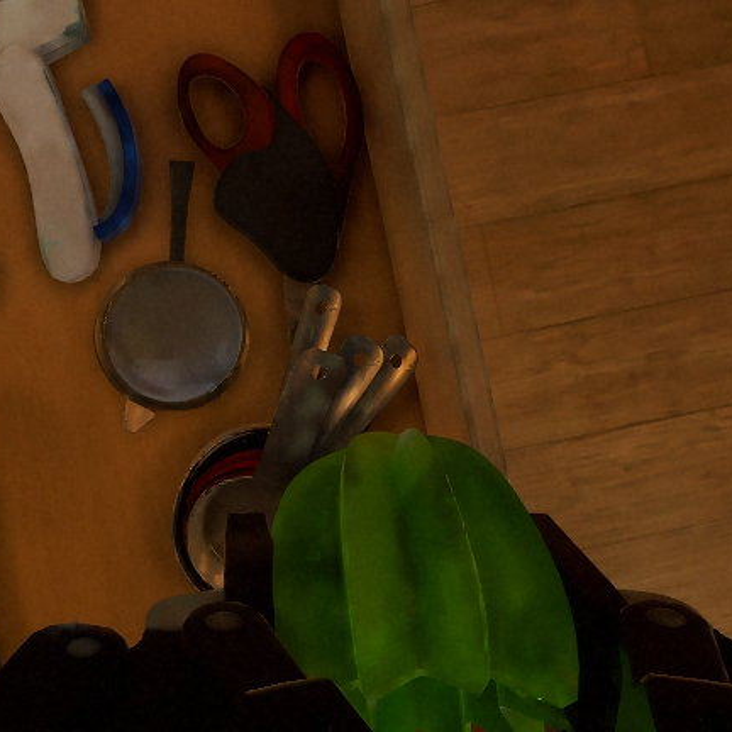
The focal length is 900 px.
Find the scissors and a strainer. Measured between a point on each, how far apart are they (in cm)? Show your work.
Scissors: pixel (251, 195), depth ≈ 43.9 cm
Strainer: pixel (194, 344), depth ≈ 43.1 cm
Offset across the image ≈ 7.8 cm
Depth offset = 43.9 − 43.1 = 0.8 cm
Straight-line distance = √(offset across the image² + depth offset²) = √(7.8² + 0.8²) = 7.8 cm
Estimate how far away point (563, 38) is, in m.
1.08
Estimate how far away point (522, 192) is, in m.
1.08
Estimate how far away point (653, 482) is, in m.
1.08
